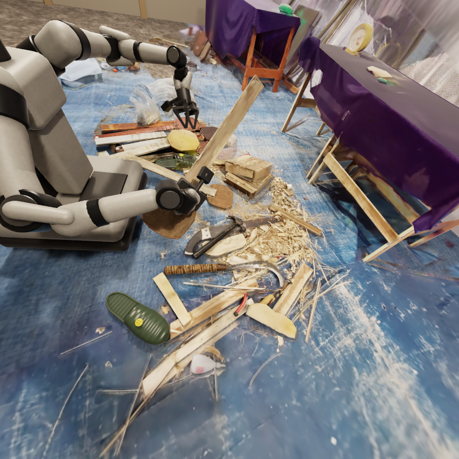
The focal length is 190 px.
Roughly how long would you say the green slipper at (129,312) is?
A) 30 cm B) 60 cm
A
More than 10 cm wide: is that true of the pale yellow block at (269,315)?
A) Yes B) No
B
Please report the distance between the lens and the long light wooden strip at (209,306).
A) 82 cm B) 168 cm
A
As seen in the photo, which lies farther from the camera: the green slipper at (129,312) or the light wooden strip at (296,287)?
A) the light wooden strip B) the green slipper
A
